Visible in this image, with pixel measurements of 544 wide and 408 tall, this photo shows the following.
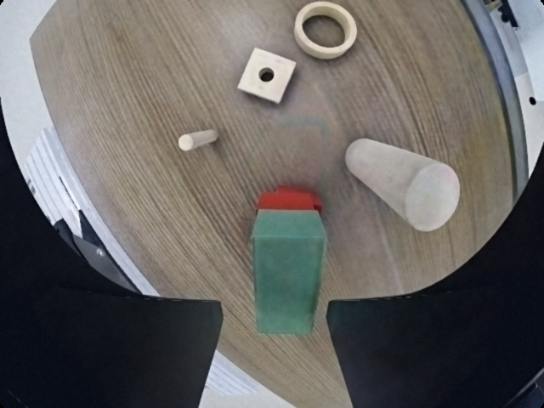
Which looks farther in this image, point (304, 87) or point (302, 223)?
point (304, 87)

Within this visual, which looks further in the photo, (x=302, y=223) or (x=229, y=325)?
(x=229, y=325)

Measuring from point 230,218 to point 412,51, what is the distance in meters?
0.20

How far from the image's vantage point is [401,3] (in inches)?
4.43

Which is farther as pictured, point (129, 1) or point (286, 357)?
point (286, 357)

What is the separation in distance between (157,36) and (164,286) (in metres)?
0.23

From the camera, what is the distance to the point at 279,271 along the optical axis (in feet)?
0.31

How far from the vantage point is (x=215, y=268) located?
0.20m

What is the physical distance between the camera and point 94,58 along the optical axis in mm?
135

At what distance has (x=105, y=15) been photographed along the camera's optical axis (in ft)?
0.39

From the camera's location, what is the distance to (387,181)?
0.09m

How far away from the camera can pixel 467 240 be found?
7.14 inches

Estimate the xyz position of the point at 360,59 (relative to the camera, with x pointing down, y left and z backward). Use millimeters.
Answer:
(-102, -63, -135)

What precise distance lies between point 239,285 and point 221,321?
0.368 feet

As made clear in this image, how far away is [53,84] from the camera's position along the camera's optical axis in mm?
140

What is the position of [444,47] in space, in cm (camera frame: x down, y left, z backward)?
(-12.8, -14.0, -12.1)

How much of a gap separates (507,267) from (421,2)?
0.703ft
